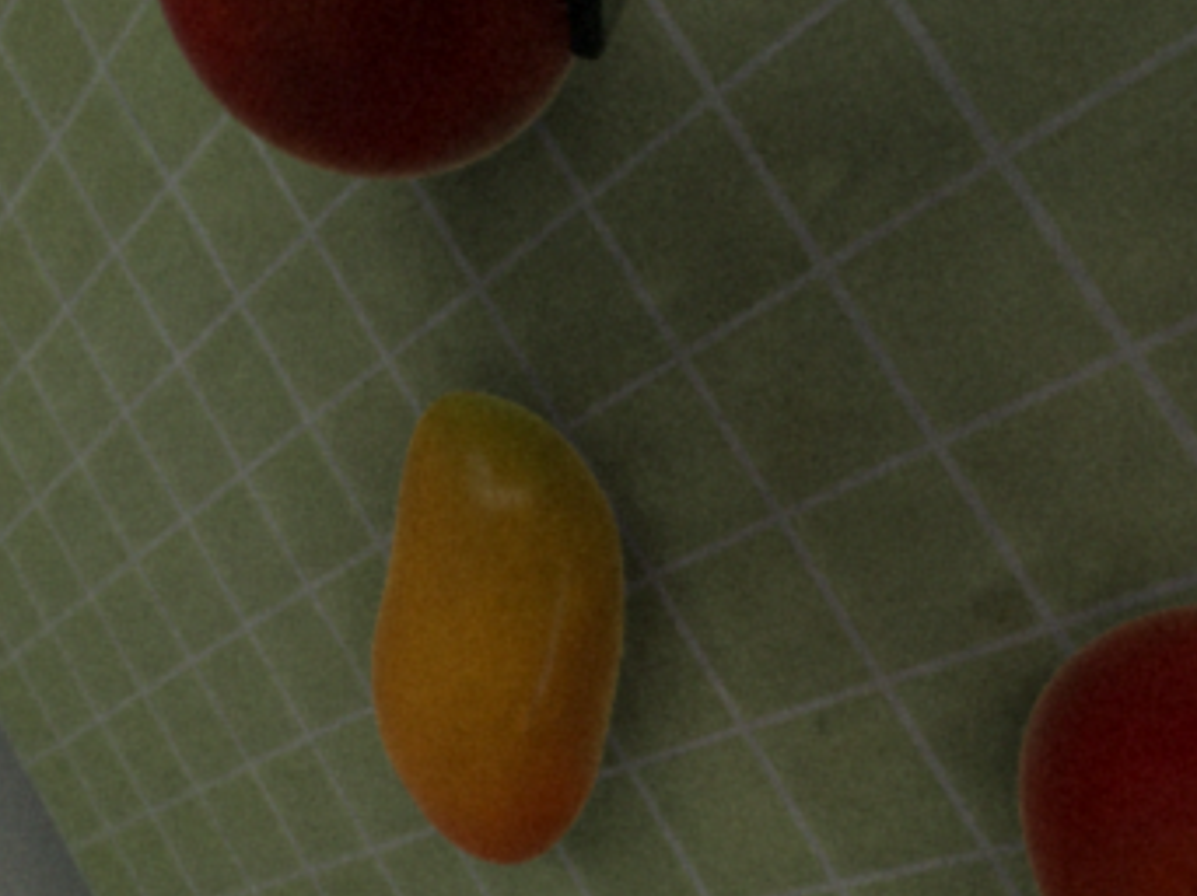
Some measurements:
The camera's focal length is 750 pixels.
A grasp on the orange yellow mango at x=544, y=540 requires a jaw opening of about 6.1 cm.
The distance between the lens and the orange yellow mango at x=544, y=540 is 16.7 cm.
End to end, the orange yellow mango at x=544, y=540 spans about 10.8 cm.
